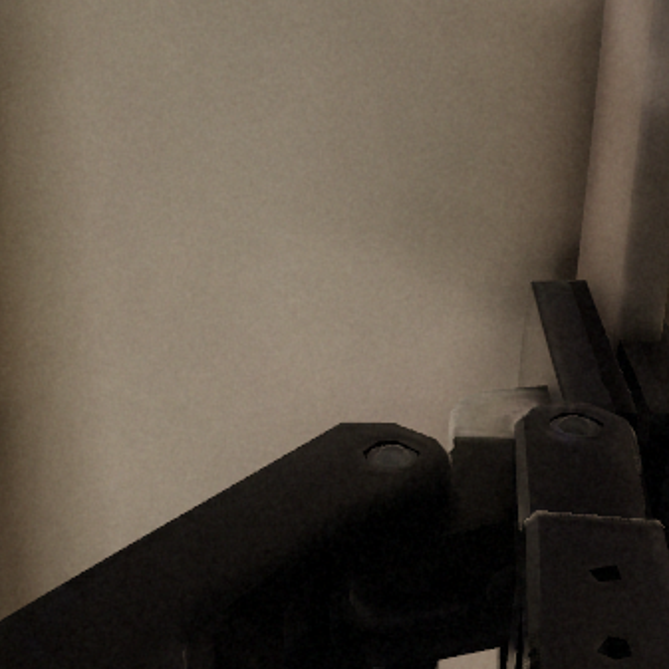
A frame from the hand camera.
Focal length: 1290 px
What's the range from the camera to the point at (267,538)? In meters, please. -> 0.106 m
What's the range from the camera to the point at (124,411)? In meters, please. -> 0.179 m
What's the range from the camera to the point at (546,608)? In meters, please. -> 0.092 m
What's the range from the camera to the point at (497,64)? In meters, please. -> 0.160 m
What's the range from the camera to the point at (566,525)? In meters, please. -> 0.101 m
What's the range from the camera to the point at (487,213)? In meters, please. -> 0.168 m
